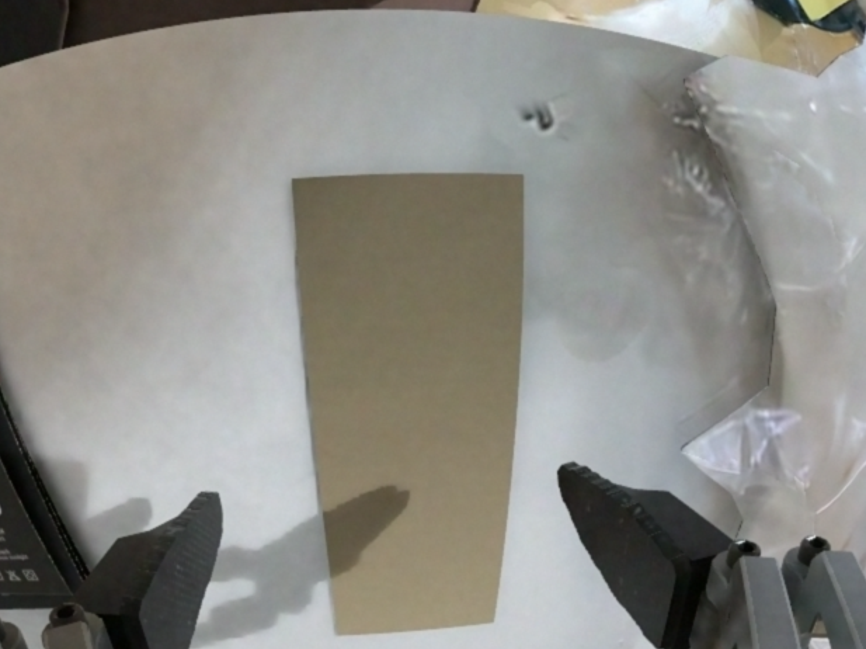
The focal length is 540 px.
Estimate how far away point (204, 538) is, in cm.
10.9
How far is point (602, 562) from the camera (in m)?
0.100
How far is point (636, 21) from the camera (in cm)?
53.0
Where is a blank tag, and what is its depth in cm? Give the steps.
Position in the image: (428, 329)
Edge pixels: (311, 407), (517, 396)
Span in the image = sqrt((517 - 311)^2 + (407 - 396)^2) = 206 px
True span: about 6.6 cm
Depth = focal length * true span / span in the image = 540 * 6.6 / 206 = 17.3 cm
